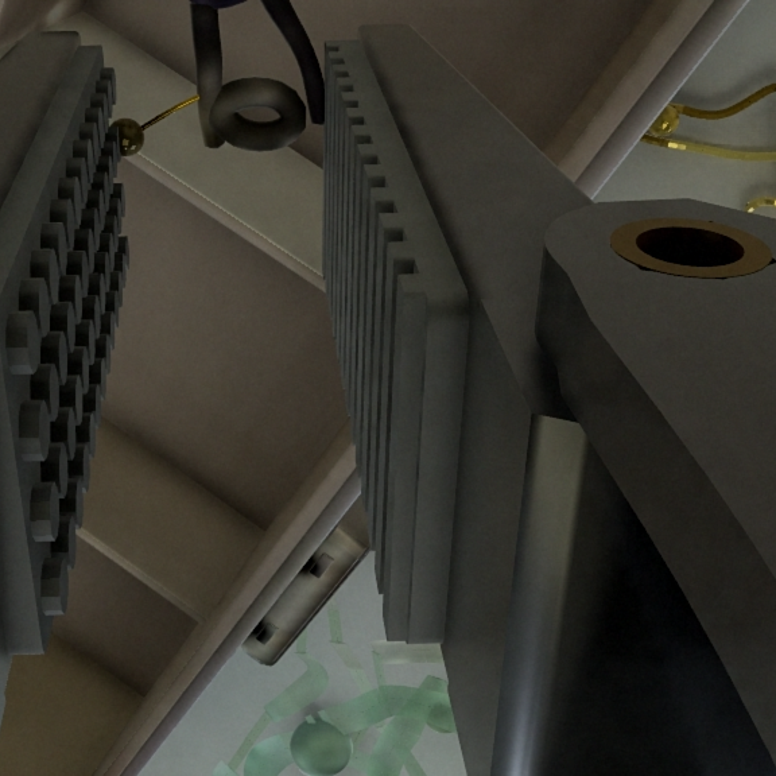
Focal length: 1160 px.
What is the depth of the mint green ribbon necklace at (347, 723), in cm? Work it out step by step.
True span ~ 3.6 cm
Endpoints: (288, 686), (424, 772)
Apparent span = sqrt((424 - 288)**2 + (772 - 686)**2) = 161 px
Distance from the camera = focal length * true span / apparent span = 1160 * 3.6 / 161 = 25.9 cm
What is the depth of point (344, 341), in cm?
8.9
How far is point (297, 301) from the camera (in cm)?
21.2
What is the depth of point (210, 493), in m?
0.24
